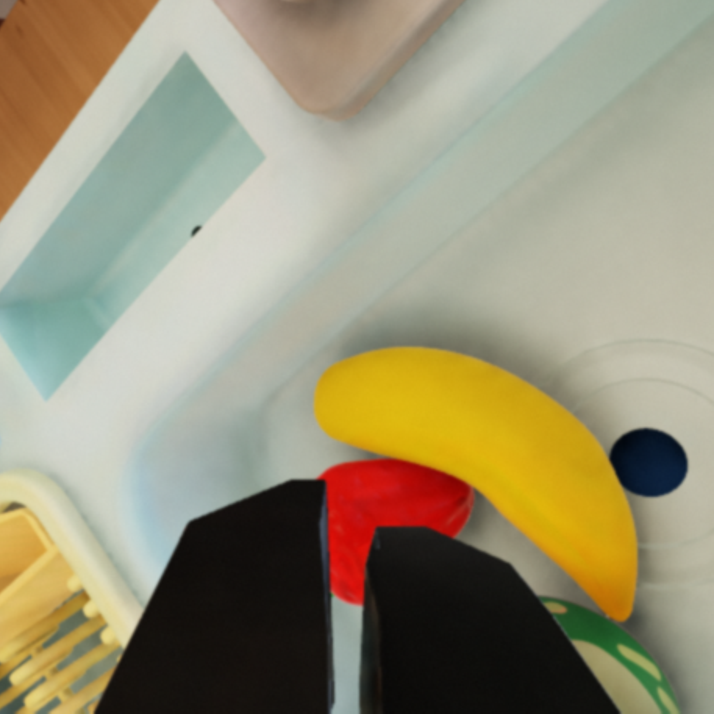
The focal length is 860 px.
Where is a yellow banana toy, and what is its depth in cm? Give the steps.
Pixel: (575, 503)
Edges: (348, 357), (637, 543)
Size in the image = sqrt((637 - 348)**2 + (543 - 357)**2) = 344 px
Physical size ~ 8.3 cm
Distance = focal length * physical size / size in the image = 860 * 8.3 / 344 = 20.8 cm
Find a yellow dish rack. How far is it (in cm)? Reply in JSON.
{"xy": [2, 571], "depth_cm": 26.8}
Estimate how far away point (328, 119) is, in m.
0.175
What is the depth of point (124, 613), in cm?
21.5
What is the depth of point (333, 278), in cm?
19.8
